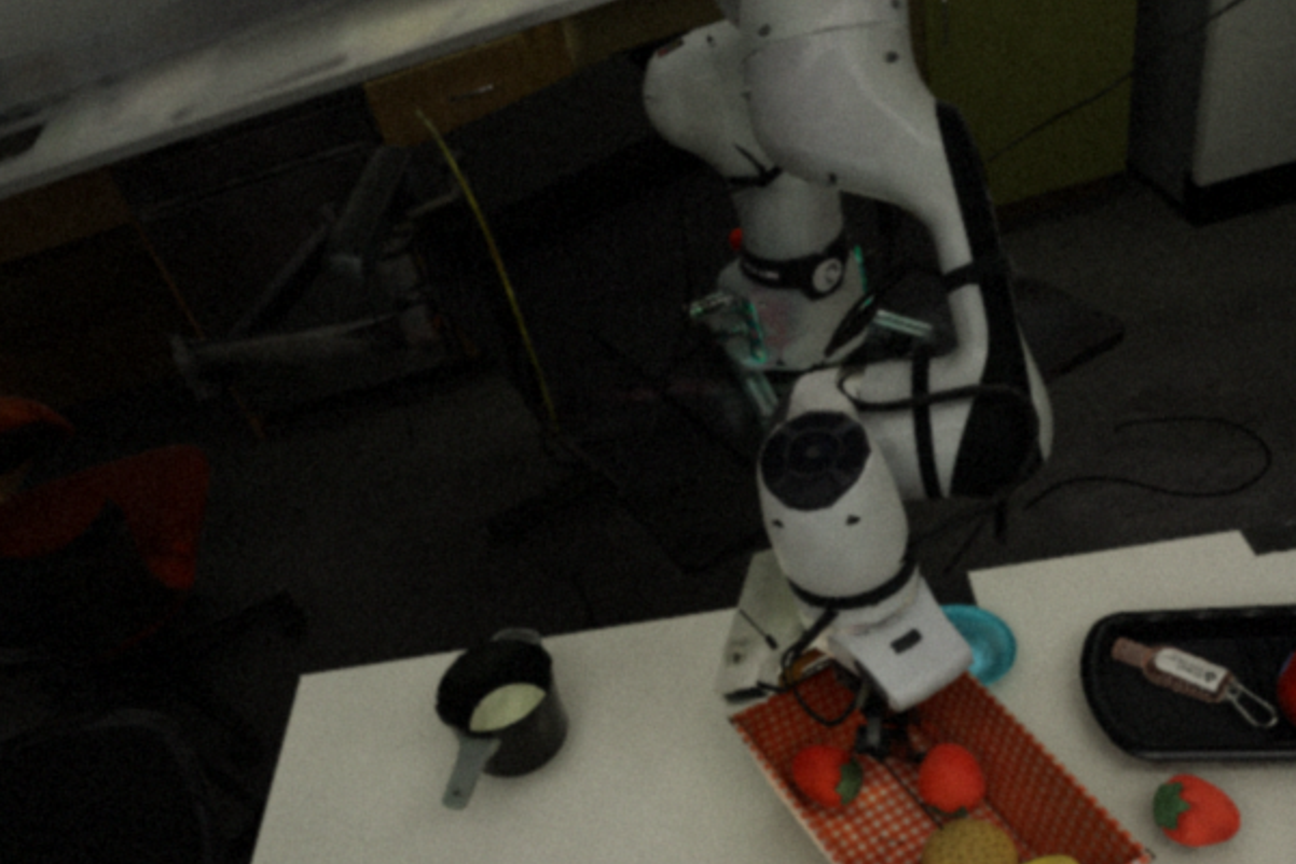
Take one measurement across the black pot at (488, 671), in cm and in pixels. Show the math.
Physical size ≈ 13.0 cm
Opposite edges: (459, 657), (520, 777)
Apparent size = √((520 - 459)² + (777 - 657)²) = 135 px
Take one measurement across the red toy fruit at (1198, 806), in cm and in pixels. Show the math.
Physical size ≈ 4.9 cm
Opposite edges: (1180, 844), (1210, 784)
Apparent size = √((1210 - 1180)² + (844 - 784)²) = 67 px
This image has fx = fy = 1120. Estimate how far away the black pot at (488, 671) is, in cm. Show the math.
Distance from the camera = focal length · physical size / apparent size = 1120 · 13.0 / 135 = 107.9 cm
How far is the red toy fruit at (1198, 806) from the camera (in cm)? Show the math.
Distance from the camera = focal length · physical size / apparent size = 1120 · 4.9 / 67 = 81.9 cm
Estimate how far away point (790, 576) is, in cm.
74.9
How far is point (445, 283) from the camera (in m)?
1.799
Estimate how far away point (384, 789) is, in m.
1.096
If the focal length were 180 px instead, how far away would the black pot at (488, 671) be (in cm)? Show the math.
Distance from the camera = focal length · physical size / apparent size = 180 · 13.0 / 135 = 17.3 cm
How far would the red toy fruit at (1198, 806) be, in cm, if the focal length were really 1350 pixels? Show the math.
Distance from the camera = focal length · physical size / apparent size = 1350 · 4.9 / 67 = 98.7 cm
